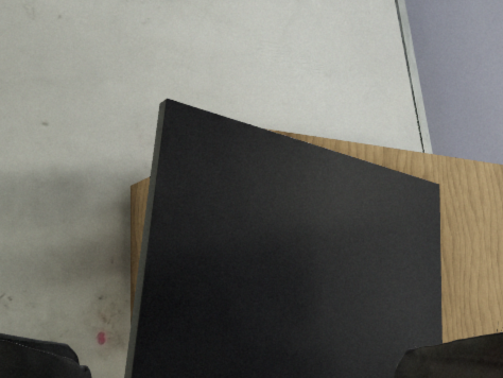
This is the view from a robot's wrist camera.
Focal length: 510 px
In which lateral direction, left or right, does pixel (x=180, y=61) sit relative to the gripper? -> left
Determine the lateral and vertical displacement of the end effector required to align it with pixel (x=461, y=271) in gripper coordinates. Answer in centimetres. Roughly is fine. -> right by 9 / down by 4
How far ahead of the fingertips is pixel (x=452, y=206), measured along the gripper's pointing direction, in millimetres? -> 111
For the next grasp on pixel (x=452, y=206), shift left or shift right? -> right
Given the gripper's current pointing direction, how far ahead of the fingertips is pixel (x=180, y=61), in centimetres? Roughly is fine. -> 20
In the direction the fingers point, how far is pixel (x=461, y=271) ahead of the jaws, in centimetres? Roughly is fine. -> 10
